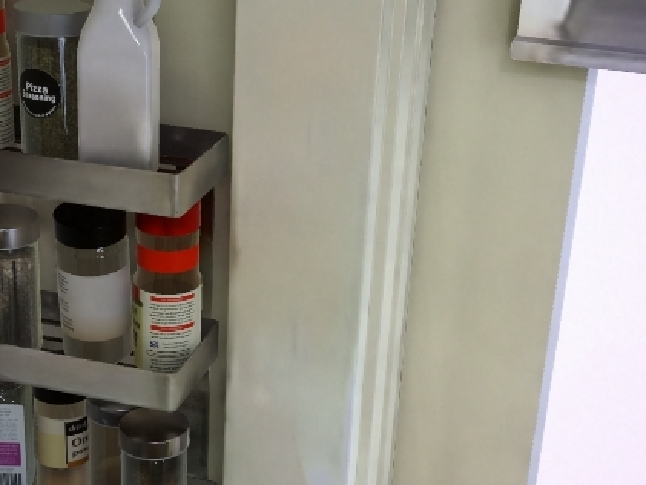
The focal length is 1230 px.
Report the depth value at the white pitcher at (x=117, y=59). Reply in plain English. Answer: Somewhere near 26.5 inches.
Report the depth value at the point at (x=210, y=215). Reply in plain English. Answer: Somewhere near 30.5 inches.
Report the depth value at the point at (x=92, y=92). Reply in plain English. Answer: Somewhere near 26.8 inches.
